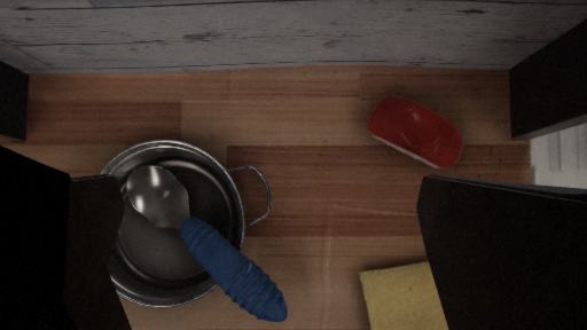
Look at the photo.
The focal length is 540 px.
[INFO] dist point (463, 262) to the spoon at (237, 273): 21.9 cm
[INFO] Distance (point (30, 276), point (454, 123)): 35.8 cm
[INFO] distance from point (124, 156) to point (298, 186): 11.2 cm
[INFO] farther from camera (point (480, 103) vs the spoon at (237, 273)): point (480, 103)
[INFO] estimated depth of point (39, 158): 35.8 cm
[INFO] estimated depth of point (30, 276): 2.0 cm
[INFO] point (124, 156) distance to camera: 32.9 cm
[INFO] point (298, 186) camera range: 35.5 cm
